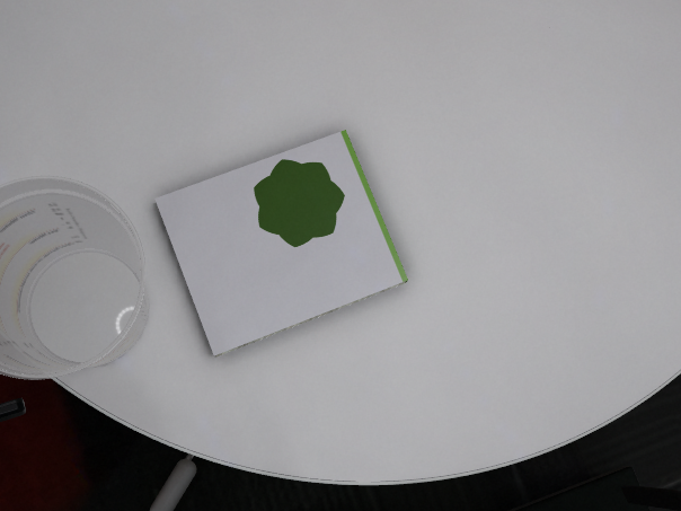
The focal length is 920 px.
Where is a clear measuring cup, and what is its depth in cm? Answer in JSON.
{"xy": [1, 272], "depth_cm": 47.4}
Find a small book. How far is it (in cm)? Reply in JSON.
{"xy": [280, 253], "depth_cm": 52.6}
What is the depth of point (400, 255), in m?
0.543
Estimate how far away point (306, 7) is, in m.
0.569
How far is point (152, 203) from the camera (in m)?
0.537
